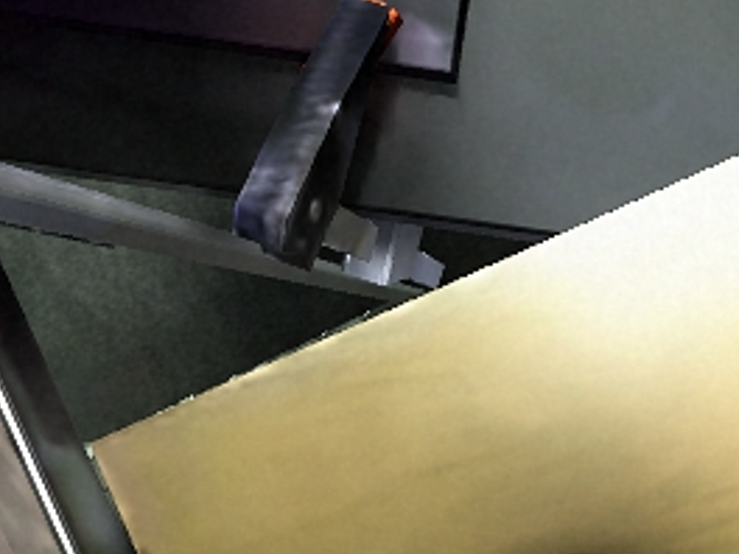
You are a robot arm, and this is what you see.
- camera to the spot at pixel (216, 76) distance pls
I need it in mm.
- 324 millimetres.
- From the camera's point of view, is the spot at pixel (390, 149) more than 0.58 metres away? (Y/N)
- N.
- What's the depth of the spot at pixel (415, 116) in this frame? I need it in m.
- 0.294 metres.
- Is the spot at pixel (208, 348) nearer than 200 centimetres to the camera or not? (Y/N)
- Y.
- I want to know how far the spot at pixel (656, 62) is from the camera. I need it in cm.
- 26.1 centimetres.
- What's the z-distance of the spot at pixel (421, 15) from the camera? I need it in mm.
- 284 millimetres.
